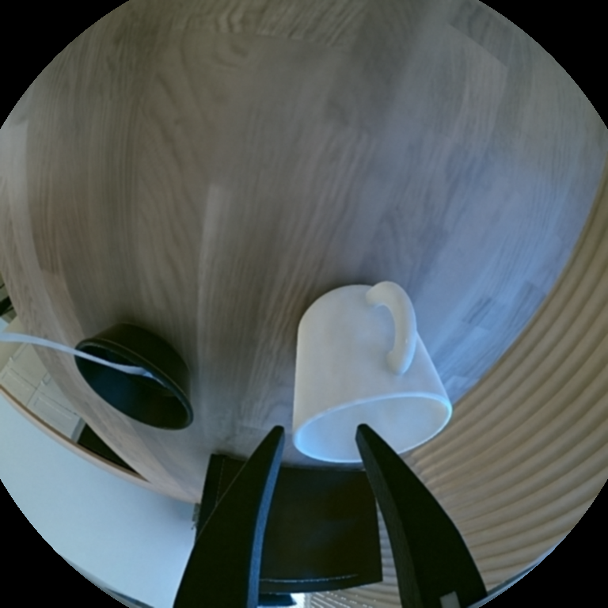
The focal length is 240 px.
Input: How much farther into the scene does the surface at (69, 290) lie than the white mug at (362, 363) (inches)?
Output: 2.3in.
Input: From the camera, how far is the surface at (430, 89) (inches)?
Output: 3.1in.
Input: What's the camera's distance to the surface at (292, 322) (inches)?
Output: 6.7in.
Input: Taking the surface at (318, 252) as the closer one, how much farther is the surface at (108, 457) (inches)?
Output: 26.3in.
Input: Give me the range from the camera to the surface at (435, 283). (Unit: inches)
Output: 5.9in.
